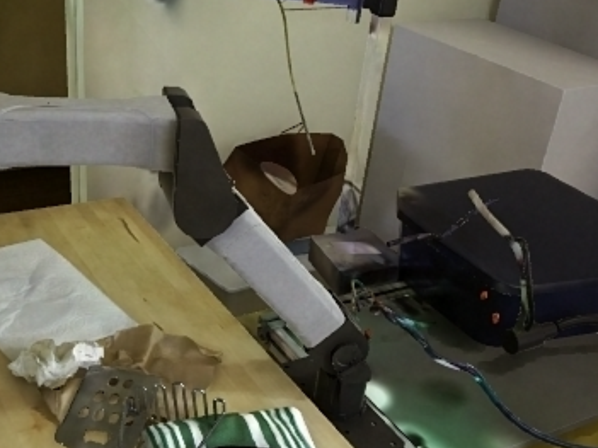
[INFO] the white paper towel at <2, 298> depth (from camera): 41 inches
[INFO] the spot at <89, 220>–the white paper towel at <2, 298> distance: 10 inches
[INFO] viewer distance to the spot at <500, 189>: 54 inches
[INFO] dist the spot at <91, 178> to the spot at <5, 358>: 71 inches
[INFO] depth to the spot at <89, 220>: 50 inches
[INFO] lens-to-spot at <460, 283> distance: 46 inches
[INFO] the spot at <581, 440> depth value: 42 inches
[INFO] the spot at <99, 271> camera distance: 45 inches
